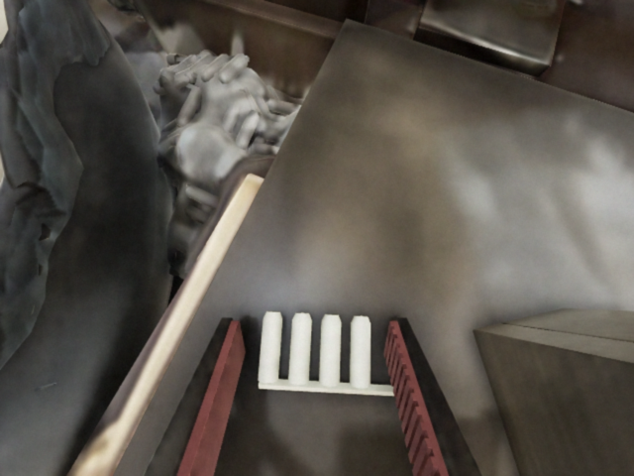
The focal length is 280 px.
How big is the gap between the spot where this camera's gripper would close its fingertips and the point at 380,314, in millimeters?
32

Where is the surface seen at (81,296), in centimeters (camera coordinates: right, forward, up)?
(-9.8, 11.5, -2.4)

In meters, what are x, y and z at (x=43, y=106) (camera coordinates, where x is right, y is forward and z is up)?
(-0.093, 0.094, 0.045)

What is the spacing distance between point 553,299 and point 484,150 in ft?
0.261

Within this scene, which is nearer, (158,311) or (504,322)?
(504,322)

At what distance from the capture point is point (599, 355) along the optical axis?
0.068m

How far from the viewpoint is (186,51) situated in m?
0.224

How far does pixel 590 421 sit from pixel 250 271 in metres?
0.125

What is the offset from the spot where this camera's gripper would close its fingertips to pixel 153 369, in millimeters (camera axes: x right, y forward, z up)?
(-78, 16, -25)

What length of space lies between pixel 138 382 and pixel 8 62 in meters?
0.131

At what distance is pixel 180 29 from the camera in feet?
0.666

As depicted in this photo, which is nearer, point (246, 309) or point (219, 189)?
point (246, 309)

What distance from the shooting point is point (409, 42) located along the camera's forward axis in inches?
6.28

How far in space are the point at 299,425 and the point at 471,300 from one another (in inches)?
3.73

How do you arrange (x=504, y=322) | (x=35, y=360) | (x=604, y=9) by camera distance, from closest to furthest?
(x=35, y=360)
(x=504, y=322)
(x=604, y=9)

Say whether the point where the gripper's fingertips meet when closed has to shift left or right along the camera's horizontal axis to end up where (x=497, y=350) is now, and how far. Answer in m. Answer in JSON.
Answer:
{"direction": "right", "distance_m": 0.072}

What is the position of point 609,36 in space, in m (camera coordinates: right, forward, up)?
(0.176, 0.167, 0.121)

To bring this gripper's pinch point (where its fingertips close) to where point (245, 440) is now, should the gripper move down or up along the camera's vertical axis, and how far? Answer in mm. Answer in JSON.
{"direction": "down", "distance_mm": 48}

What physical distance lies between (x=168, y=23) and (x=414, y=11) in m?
0.171

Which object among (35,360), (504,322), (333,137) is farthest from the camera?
(333,137)

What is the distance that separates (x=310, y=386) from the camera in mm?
116

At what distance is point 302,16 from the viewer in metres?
0.168

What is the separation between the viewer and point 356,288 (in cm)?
13.1

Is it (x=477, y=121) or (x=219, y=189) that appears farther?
(x=219, y=189)

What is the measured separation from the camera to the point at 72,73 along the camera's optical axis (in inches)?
4.65

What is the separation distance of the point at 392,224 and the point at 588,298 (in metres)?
0.096

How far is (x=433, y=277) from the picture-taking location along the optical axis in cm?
13.1
